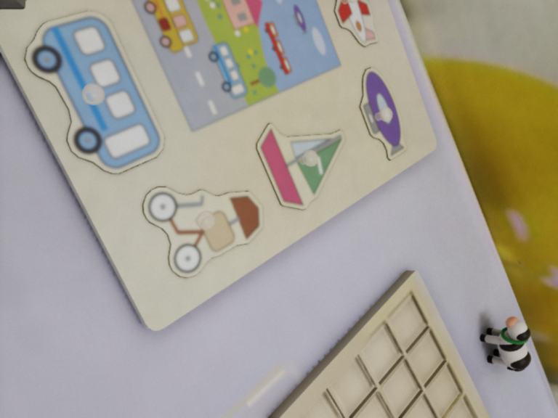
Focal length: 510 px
Question: Depth of the wooden vehicle puzzle board at (296,53) minus depth of point (149,167) (centimeters)? Just the number.
Answer: 5.1

Question: Determine the additional camera distance of point (418,133) over point (115,77). In centimeters, please. Just the number.
Answer: 11.0

Question: Need the camera-distance difference: point (381,337) minus point (27,26). In centimeters, please. Just the number.
Answer: 10.3

Question: For point (266,193) and point (136,211), whose distance to the camera is larger?
Answer: point (266,193)

